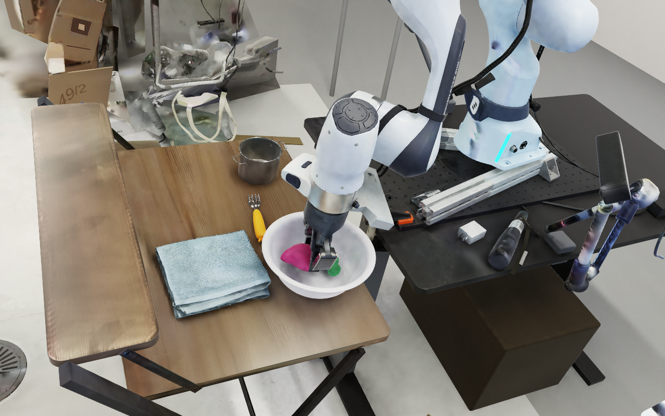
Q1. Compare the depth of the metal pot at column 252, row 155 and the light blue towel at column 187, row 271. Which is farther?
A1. the metal pot

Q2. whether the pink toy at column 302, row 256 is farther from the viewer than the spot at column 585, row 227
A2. no

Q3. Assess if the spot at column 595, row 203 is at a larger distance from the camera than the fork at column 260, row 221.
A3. yes

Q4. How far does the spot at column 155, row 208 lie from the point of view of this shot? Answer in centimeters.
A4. approximately 117 cm

